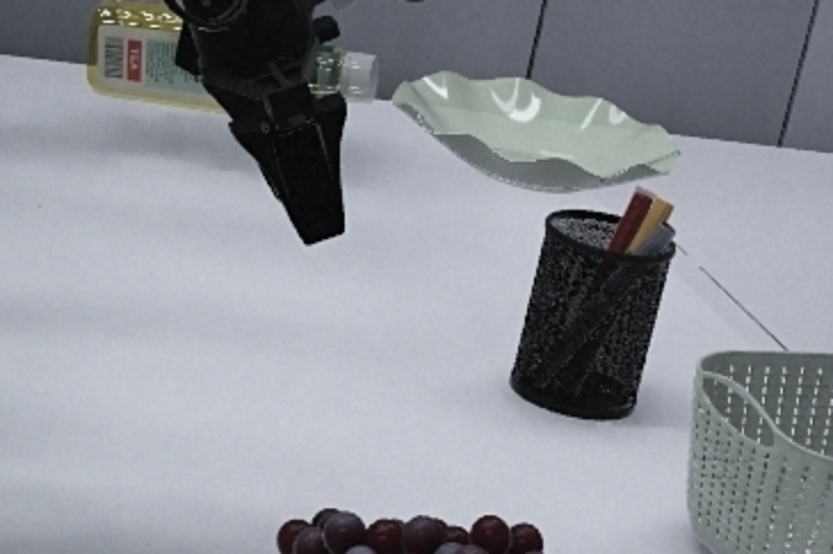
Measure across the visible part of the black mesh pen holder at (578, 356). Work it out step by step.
True span ≈ 13.6 cm
Edges: (569, 417), (615, 214)
Span in pixels = √((615 − 569)² + (417 − 214)²) = 208 px
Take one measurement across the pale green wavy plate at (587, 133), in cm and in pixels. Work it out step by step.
True span ≈ 22.2 cm
Edges: (392, 100), (670, 171)
Span in pixels = √((670 − 392)² + (171 − 100)²) = 287 px
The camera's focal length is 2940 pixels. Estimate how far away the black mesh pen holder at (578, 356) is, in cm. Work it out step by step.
Distance = focal length × true span / span in pixels = 2940 × 13.6 / 208 = 192.2 cm
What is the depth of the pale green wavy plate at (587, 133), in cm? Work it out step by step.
Distance = focal length × true span / span in pixels = 2940 × 22.2 / 287 = 227.4 cm
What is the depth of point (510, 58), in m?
2.457
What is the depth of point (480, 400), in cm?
181.3
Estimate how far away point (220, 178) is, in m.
2.120
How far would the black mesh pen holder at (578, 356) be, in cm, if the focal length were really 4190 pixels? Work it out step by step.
Distance = focal length × true span / span in pixels = 4190 × 13.6 / 208 = 274.0 cm
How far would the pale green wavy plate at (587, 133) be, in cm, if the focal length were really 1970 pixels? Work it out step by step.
Distance = focal length × true span / span in pixels = 1970 × 22.2 / 287 = 152.4 cm
